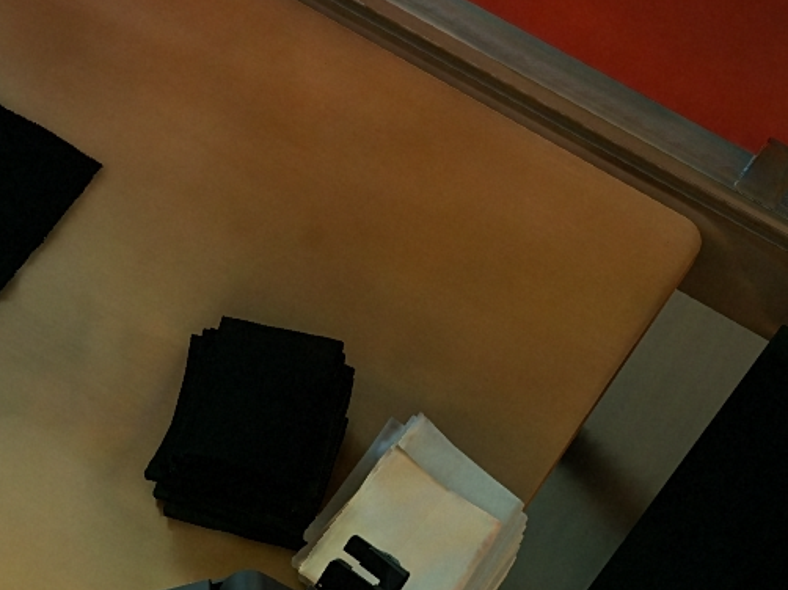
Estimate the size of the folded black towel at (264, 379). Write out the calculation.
Physical size ~ 16.8 cm
Endpoints: (233, 474), (282, 328)
Size in pixels = sqrt((282 - 233)**2 + (474 - 328)**2) = 154 px
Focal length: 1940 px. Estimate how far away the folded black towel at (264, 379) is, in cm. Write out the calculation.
Distance from the camera = focal length * physical size / size in pixels = 1940 * 16.8 / 154 = 211.6 cm
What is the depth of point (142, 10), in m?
2.331
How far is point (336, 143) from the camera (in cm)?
225.3
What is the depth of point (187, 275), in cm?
217.6
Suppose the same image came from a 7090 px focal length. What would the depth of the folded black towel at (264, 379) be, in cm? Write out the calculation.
Distance from the camera = focal length * physical size / size in pixels = 7090 * 16.8 / 154 = 773.5 cm
